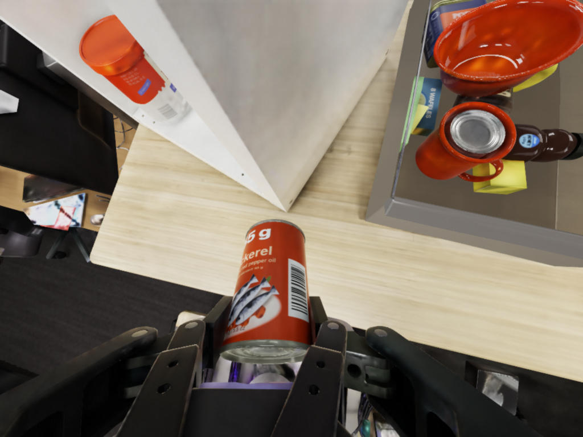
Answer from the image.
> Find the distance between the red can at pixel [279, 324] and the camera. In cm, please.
Estimated at 9.1 centimeters.
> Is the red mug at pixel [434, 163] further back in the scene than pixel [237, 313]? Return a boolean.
True
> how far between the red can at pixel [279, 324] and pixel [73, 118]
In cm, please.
Somewhere around 74.8 centimeters.
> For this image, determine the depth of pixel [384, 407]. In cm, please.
6.7 centimeters, roughly.
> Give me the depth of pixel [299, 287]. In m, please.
0.112 meters.
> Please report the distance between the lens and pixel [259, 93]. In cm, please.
10.7 centimeters from the camera.
